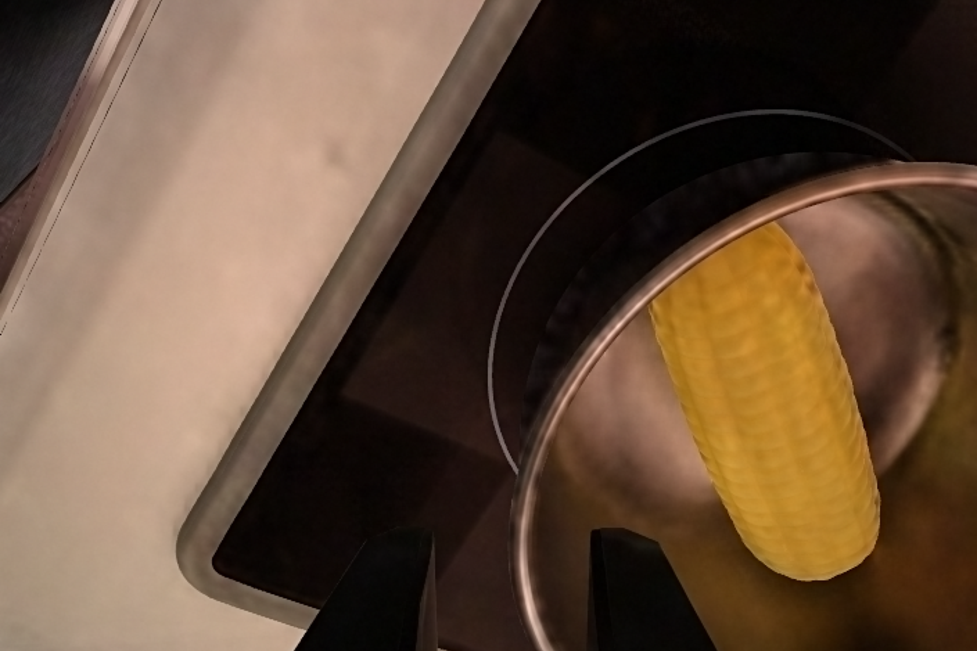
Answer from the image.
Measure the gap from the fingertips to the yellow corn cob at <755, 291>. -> 64 mm
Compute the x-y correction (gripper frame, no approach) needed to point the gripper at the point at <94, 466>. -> left by 86 mm, then down by 14 mm
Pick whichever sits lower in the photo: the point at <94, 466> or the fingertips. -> the fingertips
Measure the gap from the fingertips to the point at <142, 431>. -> 93 mm
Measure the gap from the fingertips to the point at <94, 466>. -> 101 mm
